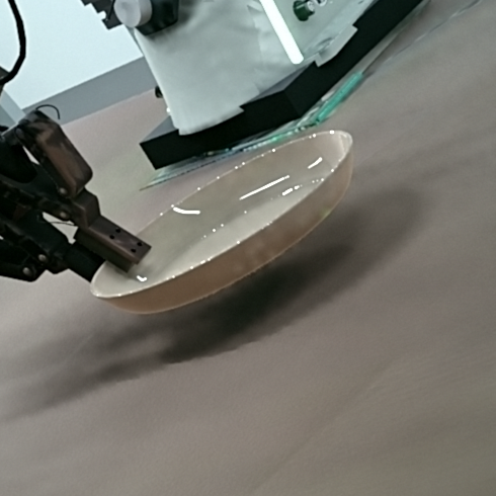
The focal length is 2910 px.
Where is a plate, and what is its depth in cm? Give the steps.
Position in the image: (255, 226)
Endpoints: (106, 302), (353, 154)
Span in the image = √((353 − 106)² + (302 − 154)²) = 288 px
True span ≈ 18.2 cm
Depth = focal length × true span / span in the image = 2910 × 18.2 / 288 = 183.9 cm
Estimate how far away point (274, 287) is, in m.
1.879
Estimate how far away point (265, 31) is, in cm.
225.9
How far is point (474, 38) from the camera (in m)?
2.175
